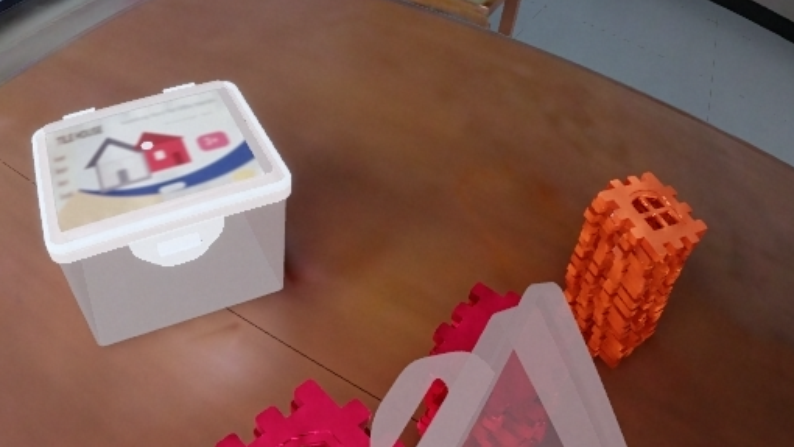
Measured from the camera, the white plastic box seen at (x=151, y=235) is 27 centimetres away.
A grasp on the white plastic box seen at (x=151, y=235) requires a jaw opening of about 12 centimetres.
